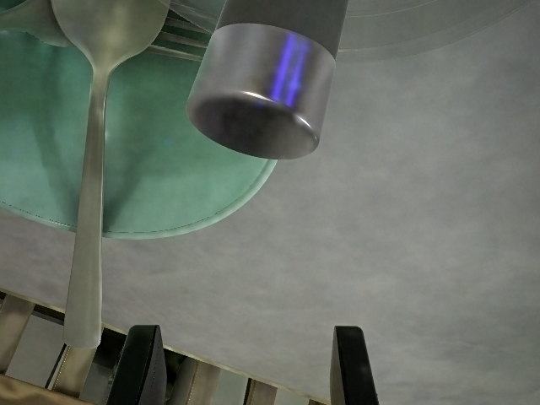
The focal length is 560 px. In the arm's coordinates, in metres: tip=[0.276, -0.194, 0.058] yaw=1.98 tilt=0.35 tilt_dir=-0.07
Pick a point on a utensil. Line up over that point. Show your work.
Utensil: at (108, 45)
Where the gripper would land: (307, 56)
Offset right in the image ≈ -0.068 m
Offset up in the image ≈ 0.023 m
Image right, in the arm's axes = (cos(yaw), sin(yaw)) = (cos(1.98), sin(1.98)) = (-0.398, 0.917)
Image up, in the arm's axes = (-sin(yaw), cos(yaw)) = (-0.917, -0.398)
Move = offset right × image right + offset up × image up = -0.068 × (-0.398, 0.917) + 0.023 × (-0.917, -0.398) = (0.006, -0.072) m
Goal = tip + move = (0.276, -0.194) + (0.006, -0.072) = (0.282, -0.266) m
Length of the move = √(0.006² + (-0.072)²) = 0.072 m
Lined up before the move (within 0.02 m)? 0.072 ≥ 0.02, so no
